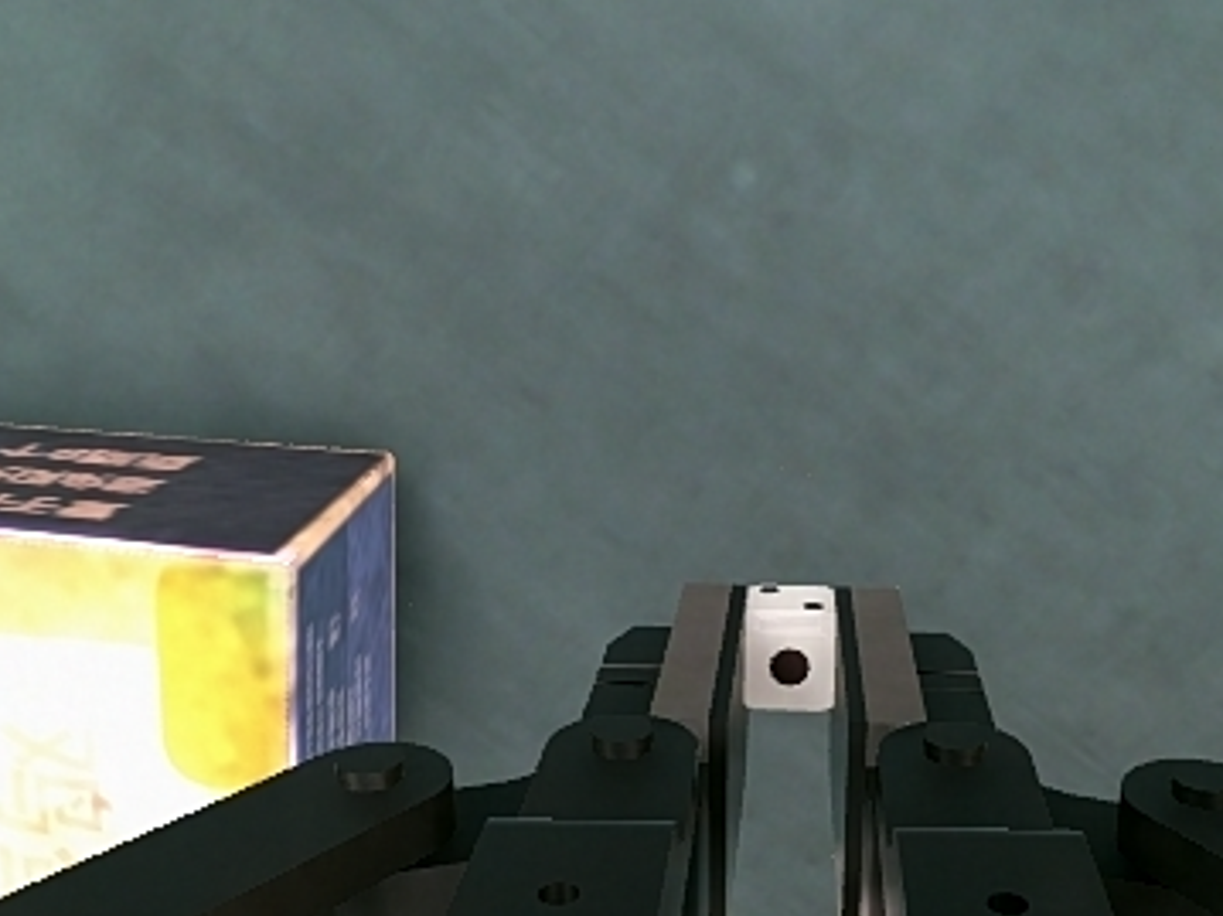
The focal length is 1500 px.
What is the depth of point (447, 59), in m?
0.22
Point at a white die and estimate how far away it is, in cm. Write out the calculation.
Location: (785, 648)
Endpoints: (788, 586), (788, 710)
Apparent size = 710 - 586 = 124 px
Physical size ≈ 1.3 cm
Depth = focal length × physical size / apparent size = 1500 × 1.3 / 124 = 15.7 cm
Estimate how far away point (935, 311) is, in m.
0.23
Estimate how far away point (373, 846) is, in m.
0.10
